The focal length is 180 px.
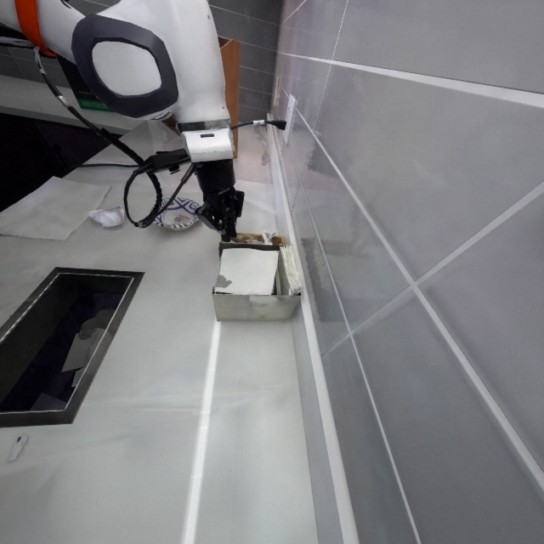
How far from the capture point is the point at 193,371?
1.121ft

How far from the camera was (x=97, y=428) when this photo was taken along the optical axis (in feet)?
0.900

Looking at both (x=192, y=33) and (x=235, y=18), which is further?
(x=235, y=18)

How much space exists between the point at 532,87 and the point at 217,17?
179.8cm

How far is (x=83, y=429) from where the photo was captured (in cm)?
27.1

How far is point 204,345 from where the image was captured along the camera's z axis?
0.373 meters

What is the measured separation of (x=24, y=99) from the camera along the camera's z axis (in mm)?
1023

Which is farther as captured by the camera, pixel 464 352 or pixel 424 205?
pixel 424 205

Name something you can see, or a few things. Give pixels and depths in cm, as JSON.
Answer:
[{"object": "flat white paper sheet", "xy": [65, 205], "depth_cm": 55.4}, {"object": "napkin box", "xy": [251, 304], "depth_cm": 36.3}]

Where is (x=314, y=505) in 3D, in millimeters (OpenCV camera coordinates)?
(60, 327, 258)

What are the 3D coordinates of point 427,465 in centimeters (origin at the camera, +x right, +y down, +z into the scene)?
(10.5, 13.0, 12.4)

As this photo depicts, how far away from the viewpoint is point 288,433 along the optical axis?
0.308 metres

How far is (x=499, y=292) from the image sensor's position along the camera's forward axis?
9.4 cm

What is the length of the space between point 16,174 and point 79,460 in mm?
1854

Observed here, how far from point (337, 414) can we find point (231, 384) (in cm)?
19.0

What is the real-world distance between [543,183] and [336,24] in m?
0.437

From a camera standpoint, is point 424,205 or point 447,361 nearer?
point 447,361

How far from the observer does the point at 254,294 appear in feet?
1.134
